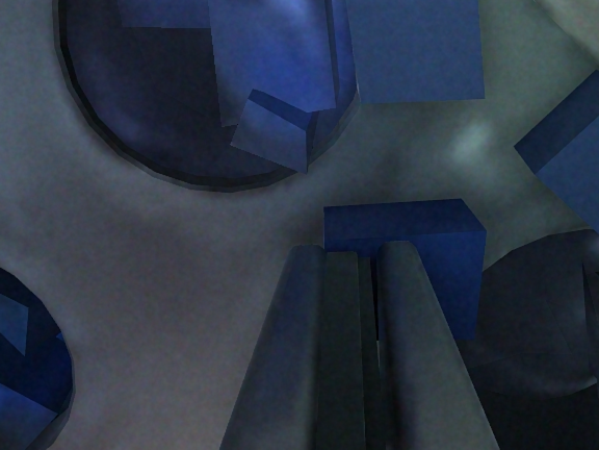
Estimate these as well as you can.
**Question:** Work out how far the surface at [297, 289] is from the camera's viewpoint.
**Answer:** 63 mm

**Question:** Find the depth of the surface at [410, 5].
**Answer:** 65 mm

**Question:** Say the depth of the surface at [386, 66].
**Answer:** 67 mm

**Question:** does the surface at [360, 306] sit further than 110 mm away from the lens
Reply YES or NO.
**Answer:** NO

